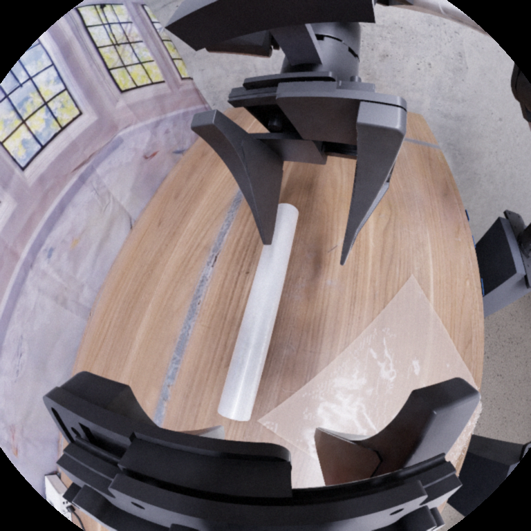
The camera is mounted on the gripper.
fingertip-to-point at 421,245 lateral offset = Right by 247 millimetres.
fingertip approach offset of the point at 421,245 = 207 millimetres.
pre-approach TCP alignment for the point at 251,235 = Left by 37 millimetres, then up by 131 millimetres.
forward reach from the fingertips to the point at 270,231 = 89 millimetres.
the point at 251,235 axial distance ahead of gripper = 274 millimetres.
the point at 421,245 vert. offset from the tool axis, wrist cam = Up by 122 millimetres.
